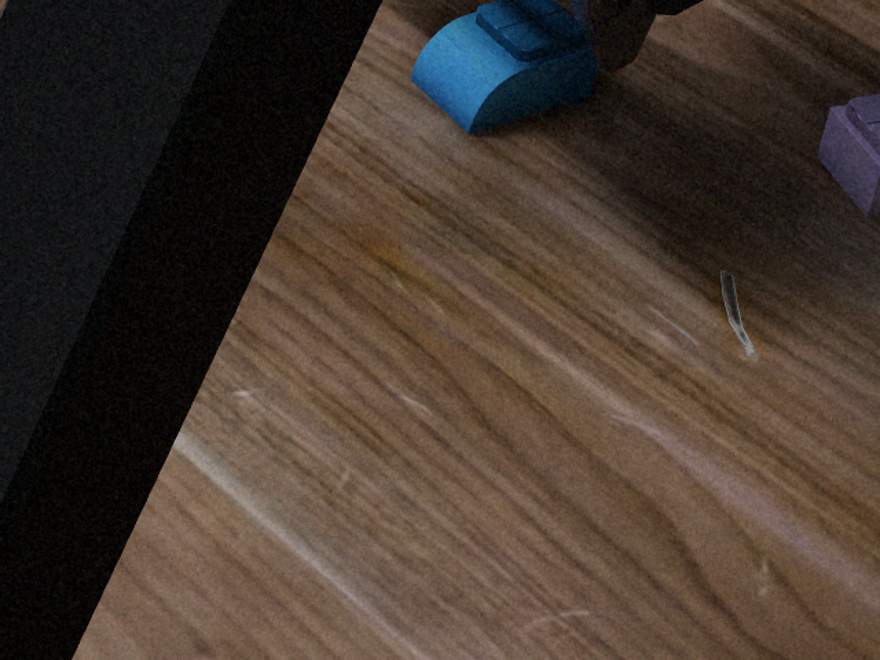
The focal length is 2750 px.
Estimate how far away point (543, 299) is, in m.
0.783
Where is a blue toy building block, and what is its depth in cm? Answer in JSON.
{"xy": [506, 80], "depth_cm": 83.3}
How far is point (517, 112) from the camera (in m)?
0.845
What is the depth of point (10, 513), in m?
0.396
